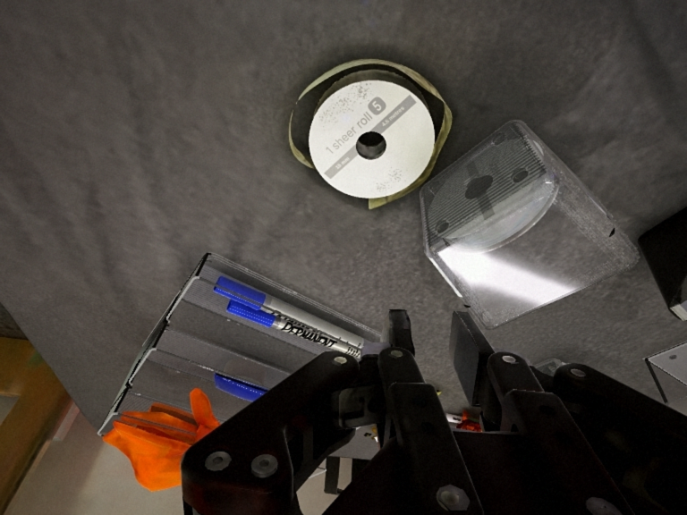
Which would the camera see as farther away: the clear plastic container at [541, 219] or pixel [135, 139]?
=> Pixel [135, 139].
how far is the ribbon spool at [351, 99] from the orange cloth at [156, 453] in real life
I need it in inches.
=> 14.9 inches.
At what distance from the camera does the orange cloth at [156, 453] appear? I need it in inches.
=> 14.5 inches.
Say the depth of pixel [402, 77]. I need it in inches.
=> 9.1 inches.
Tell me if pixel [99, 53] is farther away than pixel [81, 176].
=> No.
